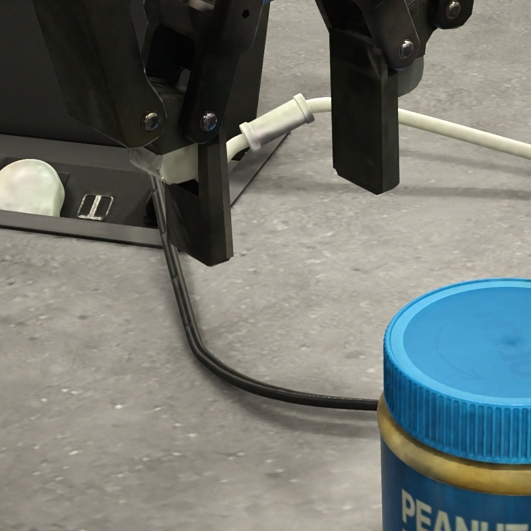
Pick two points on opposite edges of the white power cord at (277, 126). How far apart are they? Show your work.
Physical size ≈ 1.3 cm
Endpoints: (269, 112), (282, 135)
Size in the image = √((282 − 269)² + (135 − 112)²) = 26 px
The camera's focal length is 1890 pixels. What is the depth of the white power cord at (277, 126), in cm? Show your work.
Depth = focal length × physical size / size in the image = 1890 × 1.3 / 26 = 94.5 cm
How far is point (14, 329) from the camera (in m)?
0.799
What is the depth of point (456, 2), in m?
0.523
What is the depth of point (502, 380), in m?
0.519
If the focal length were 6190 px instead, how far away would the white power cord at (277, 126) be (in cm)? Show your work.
Depth = focal length × physical size / size in the image = 6190 × 1.3 / 26 = 309.5 cm
